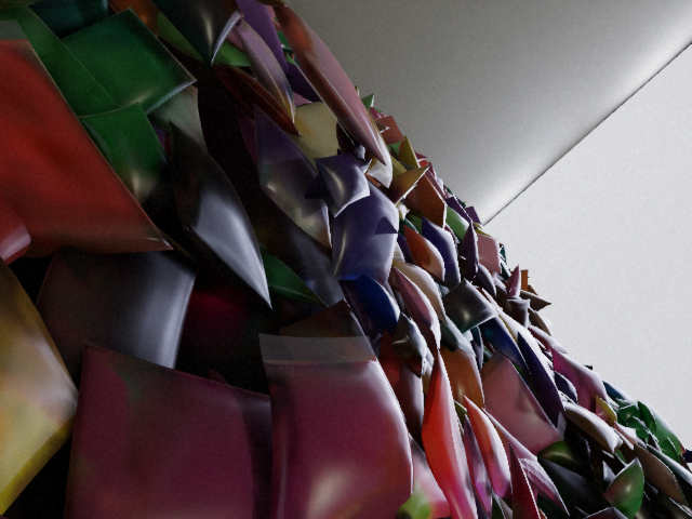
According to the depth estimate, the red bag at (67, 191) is 13.1cm from the camera.
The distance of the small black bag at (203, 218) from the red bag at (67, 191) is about 4.0cm.
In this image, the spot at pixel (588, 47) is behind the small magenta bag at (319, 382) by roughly 139.6cm.
